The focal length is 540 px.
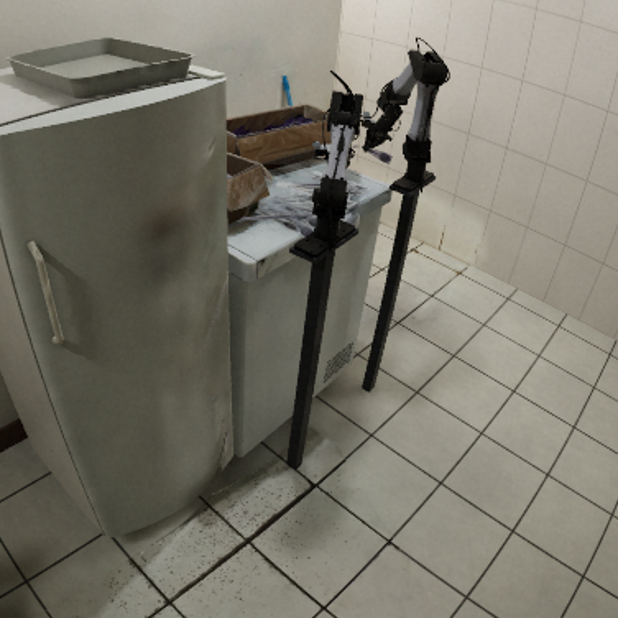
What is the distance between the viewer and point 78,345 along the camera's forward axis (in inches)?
43.29

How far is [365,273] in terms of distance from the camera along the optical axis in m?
2.07

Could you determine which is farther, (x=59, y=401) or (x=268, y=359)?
(x=268, y=359)

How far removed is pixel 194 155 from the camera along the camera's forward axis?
1090 mm

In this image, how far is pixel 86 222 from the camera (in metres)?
0.96

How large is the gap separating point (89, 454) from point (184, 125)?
2.852 feet

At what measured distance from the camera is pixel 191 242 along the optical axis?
3.930ft

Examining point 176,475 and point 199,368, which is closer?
point 199,368

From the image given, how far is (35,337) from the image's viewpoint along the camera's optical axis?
1039mm

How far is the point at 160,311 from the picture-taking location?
1.21 metres

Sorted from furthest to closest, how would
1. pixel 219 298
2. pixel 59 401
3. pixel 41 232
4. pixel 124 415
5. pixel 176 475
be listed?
pixel 176 475, pixel 219 298, pixel 124 415, pixel 59 401, pixel 41 232

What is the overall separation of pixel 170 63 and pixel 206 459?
120.0 cm

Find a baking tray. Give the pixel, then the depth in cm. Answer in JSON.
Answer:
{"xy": [48, 68], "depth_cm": 113.8}

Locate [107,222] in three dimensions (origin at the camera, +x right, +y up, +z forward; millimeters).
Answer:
(-392, 166, 989)

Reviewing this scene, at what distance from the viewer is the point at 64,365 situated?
3.641 ft

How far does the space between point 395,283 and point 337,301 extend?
0.743ft

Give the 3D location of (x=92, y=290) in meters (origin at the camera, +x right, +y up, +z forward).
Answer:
(-0.445, 0.036, 1.047)

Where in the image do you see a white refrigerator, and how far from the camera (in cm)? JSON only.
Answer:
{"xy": [124, 281], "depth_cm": 108.8}

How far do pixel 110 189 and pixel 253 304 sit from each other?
653 mm
